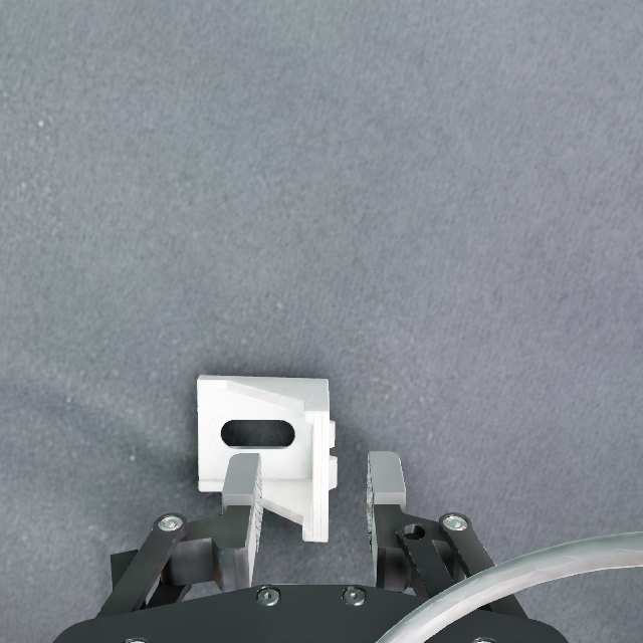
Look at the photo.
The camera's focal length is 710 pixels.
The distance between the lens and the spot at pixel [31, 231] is 212 mm.
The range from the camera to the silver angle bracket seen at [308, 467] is 216 mm.
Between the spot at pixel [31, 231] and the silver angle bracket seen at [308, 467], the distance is 109 mm.
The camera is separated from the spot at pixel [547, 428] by 220 mm.
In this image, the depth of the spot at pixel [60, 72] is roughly 205 mm.
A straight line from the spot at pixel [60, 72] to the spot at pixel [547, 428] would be 180 mm long.
